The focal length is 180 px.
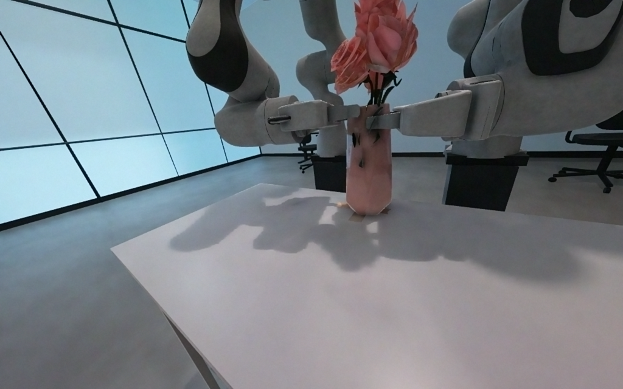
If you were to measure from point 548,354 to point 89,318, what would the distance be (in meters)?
1.88

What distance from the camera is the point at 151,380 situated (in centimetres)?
76.3

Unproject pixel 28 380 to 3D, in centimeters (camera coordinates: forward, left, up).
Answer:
(81.5, 127.6, -83.8)

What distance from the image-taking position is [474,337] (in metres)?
0.15

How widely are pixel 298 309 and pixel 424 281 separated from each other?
0.15m

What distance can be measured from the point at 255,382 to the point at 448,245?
0.900 ft

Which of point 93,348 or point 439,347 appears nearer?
point 439,347

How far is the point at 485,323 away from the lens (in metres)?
0.16

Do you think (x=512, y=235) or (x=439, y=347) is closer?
(x=439, y=347)

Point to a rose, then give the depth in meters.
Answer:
(370, 59), 0.238 meters

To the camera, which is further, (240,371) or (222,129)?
(222,129)

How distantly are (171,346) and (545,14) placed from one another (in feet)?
4.90

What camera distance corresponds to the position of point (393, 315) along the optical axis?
0.581 feet

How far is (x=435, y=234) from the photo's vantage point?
0.28 meters

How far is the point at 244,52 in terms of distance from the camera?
279mm

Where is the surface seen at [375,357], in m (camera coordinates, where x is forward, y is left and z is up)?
(0.149, -0.053, -0.134)

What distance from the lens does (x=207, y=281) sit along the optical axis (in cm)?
24.5

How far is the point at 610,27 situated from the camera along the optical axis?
0.604 ft
